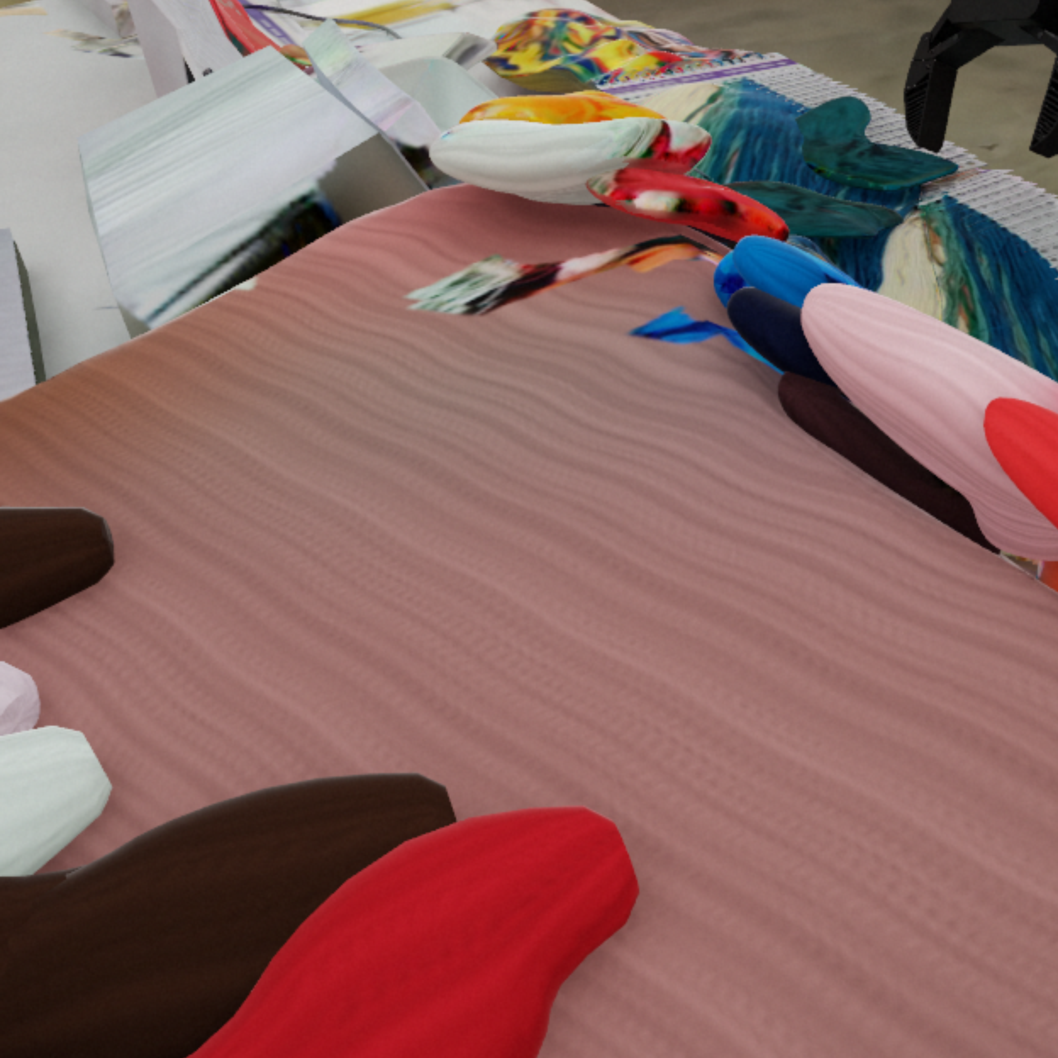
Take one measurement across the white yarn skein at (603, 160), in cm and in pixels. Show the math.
Physical span ≈ 17.5 cm
Opposite edges: (435, 164), (703, 159)
Span in the image = √((703 - 435)² + (164 - 159)²) = 268 px
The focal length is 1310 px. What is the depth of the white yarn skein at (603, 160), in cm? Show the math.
Distance from the camera = focal length · physical span / span in the image = 1310 · 17.5 / 268 = 85.5 cm
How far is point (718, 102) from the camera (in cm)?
139.7
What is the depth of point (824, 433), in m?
0.659
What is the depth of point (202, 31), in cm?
154.2
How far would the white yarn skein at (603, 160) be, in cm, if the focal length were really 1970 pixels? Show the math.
Distance from the camera = focal length · physical span / span in the image = 1970 · 17.5 / 268 = 128.6 cm
